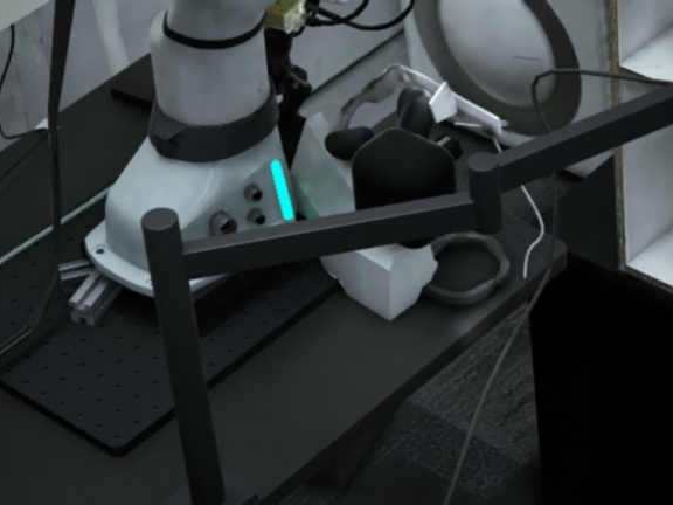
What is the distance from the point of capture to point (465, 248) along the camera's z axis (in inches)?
107.76

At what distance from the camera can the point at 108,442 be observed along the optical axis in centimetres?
254.0

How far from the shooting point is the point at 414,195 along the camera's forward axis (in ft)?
8.370

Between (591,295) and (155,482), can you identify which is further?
(591,295)

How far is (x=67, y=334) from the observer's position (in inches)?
104.97

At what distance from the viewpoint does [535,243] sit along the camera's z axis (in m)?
2.682

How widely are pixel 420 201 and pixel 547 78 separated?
183.8 centimetres

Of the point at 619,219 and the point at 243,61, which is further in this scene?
the point at 619,219

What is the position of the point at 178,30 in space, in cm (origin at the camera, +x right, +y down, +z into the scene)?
(-14.8, -20.7, 252.7)

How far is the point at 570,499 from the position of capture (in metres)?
3.636

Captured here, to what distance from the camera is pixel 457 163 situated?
432.4 centimetres

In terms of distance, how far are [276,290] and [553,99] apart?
5.027 feet

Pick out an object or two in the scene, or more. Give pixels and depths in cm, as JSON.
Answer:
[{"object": "grey ring", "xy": [465, 240], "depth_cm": 273.7}]

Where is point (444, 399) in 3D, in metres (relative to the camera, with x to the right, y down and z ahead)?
(0.155, 0.211, 3.891)

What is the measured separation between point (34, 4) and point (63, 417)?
3.782 feet

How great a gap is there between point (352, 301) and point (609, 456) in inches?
36.53

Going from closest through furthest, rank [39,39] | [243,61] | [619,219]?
[243,61]
[619,219]
[39,39]

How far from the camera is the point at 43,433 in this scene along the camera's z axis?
2577 millimetres
